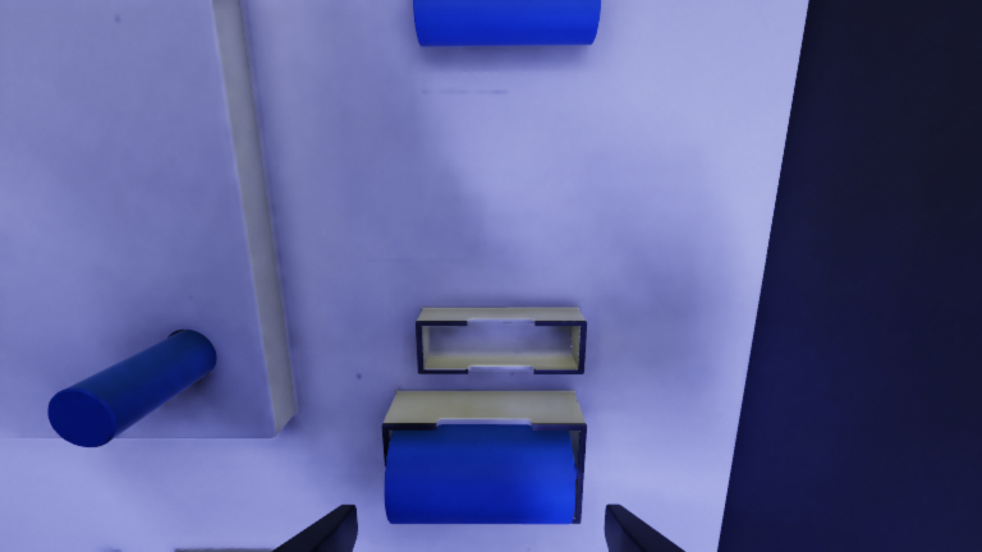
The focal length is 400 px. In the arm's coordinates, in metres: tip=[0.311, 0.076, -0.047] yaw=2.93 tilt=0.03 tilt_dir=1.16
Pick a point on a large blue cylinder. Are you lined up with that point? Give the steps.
Large blue cylinder: pixel (500, 467)
Going straight down, the gripper lands at: (481, 504)
Error right in the picture ≈ 0.006 m
Error up in the picture ≈ 0.010 m
Picture right, in the arm's axes = (cos(yaw), sin(yaw)) = (cos(2.93), sin(2.93)) = (-0.978, 0.210)
Picture up, in the arm's axes = (-sin(yaw), cos(yaw)) = (-0.210, -0.978)
Move = error right × picture right + error up × picture up = 0.006 × (-0.978, 0.210) + 0.010 × (-0.210, -0.978) = (-0.008, -0.009) m
New position = tip + move = (0.311, 0.076) + (-0.008, -0.009) = (0.303, 0.067) m
Length of the move = √((-0.008)² + (-0.009)²) = 0.012 m
Lined up (within 0.02 m)? 0.012 < 0.02, so yes
